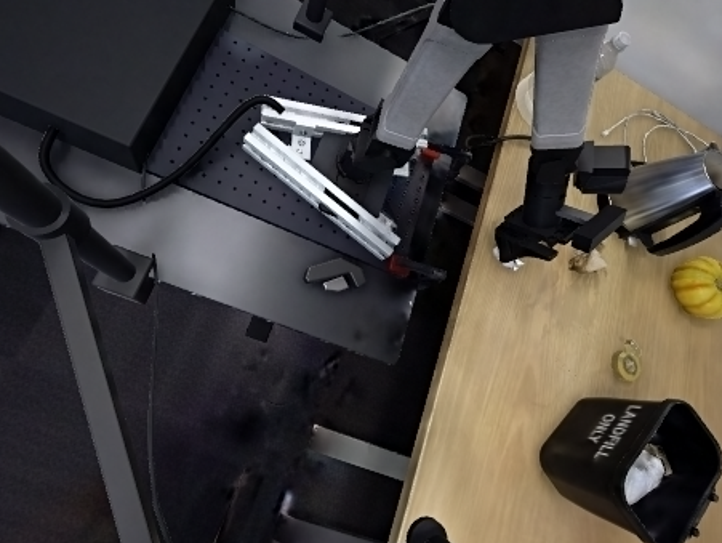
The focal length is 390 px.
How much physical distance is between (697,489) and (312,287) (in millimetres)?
629

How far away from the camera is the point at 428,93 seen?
43.7cm

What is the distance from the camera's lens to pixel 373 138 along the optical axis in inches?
20.54

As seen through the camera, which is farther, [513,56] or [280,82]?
[513,56]

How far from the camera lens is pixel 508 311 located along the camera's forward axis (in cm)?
71.8

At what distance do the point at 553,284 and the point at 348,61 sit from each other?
589mm

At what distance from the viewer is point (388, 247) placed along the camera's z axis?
64.7 centimetres

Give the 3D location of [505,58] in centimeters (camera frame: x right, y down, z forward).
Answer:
(71.0, -105.5, 192.5)

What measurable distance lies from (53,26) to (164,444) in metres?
1.091

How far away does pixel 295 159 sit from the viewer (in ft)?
2.027

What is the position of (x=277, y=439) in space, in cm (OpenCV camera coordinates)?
(-27.3, 54.5, 126.0)

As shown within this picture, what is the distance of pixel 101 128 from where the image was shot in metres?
0.490

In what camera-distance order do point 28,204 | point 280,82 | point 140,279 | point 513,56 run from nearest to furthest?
point 28,204
point 140,279
point 280,82
point 513,56

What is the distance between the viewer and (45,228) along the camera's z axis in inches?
11.43

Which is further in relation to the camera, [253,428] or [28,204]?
[253,428]

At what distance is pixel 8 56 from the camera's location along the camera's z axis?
1.529 feet

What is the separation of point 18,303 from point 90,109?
0.940 meters

